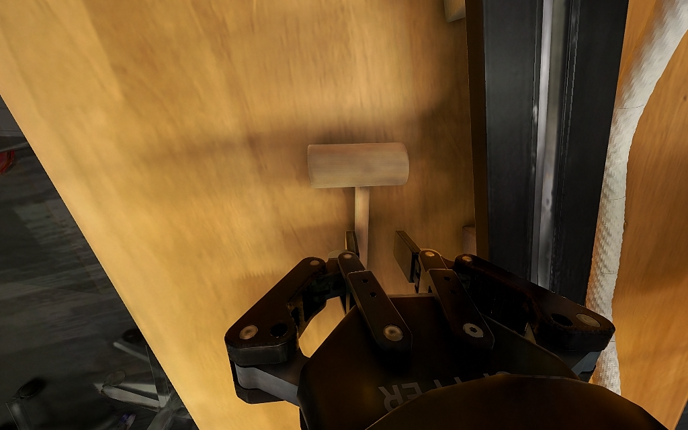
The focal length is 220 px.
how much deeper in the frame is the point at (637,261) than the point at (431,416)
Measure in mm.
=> Roughly 181 mm
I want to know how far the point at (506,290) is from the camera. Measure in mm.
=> Roughly 100 mm
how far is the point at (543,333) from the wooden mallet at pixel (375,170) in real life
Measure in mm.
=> Roughly 105 mm
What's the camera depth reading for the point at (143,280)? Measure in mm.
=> Roughly 181 mm
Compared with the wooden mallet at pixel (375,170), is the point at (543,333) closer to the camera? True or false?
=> True
